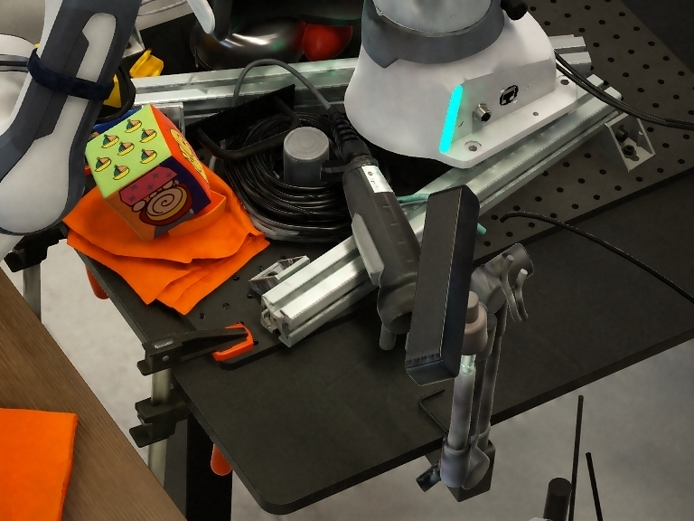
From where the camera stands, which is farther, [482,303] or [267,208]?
[267,208]

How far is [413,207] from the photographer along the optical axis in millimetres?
2503

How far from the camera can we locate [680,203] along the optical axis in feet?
8.516

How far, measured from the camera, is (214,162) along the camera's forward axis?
2573mm

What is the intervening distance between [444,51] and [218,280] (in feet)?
0.970

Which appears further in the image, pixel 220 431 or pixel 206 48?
pixel 206 48

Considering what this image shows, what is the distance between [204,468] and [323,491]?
40.6 cm

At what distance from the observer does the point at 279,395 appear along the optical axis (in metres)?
2.399

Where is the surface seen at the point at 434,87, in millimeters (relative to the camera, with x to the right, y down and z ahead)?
(80, -159, 2463)

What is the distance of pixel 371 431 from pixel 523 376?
156 millimetres

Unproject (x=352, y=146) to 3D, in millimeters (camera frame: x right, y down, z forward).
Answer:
(5, -107, 2503)

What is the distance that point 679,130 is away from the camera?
104.33 inches

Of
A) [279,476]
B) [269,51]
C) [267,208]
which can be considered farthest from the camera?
[269,51]

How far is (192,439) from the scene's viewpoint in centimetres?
267.2

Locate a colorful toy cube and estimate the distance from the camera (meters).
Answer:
(135, 186), 2.435 meters

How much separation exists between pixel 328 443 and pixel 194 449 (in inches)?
13.84

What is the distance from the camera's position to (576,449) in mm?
2485

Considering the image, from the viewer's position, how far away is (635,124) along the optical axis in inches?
103.16

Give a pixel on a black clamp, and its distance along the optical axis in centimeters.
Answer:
[230, 344], 241.2 centimeters
